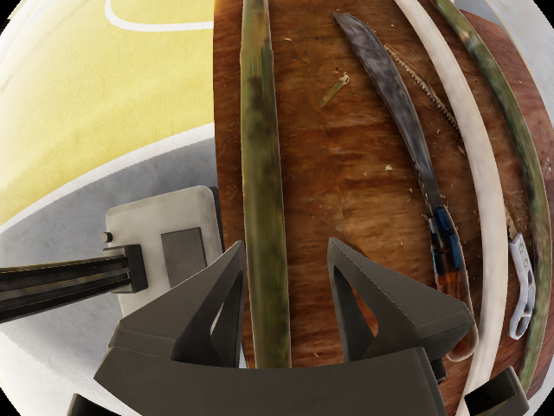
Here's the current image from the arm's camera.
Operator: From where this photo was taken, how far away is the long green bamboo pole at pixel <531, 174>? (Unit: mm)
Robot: 130
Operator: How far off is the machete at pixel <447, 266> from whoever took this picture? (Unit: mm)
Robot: 131
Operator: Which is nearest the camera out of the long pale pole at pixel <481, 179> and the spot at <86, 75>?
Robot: long pale pole at pixel <481, 179>
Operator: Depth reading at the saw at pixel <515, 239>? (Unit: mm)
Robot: 137
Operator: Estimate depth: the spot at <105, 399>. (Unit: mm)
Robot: 821
